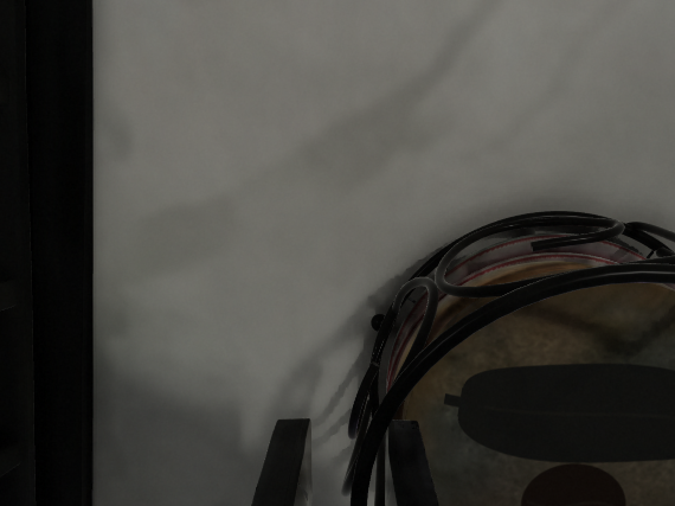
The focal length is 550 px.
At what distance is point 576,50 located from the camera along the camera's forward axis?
0.162 m

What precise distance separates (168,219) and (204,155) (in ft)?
0.082

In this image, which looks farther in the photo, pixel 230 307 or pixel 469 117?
pixel 230 307

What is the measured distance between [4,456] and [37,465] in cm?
2.2

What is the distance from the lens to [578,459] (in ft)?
0.501

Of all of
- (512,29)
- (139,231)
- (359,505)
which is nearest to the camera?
(359,505)

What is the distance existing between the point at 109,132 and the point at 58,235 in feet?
0.122

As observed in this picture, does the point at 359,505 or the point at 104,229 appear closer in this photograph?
the point at 359,505

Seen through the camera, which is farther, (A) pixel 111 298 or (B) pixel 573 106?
(A) pixel 111 298

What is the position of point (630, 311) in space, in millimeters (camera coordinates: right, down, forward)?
(76, 15, 141)

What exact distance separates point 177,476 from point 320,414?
61 mm

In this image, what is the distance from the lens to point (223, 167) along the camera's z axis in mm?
179

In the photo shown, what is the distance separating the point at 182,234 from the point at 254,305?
34mm

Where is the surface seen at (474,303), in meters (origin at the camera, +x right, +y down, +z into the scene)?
(0.038, 0.014, 0.152)

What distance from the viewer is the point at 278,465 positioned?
0.331ft

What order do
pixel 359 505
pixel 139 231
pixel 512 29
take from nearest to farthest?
pixel 359 505, pixel 512 29, pixel 139 231

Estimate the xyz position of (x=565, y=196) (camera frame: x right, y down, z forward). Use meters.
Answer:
(0.072, -0.018, 0.173)

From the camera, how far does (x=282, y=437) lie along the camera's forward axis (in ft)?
0.361

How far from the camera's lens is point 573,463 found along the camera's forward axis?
15.3cm

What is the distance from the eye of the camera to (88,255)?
0.190 m

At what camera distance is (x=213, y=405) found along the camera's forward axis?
0.660 ft

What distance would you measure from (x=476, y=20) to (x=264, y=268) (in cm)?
10.2

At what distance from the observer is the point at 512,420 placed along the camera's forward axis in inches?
5.96
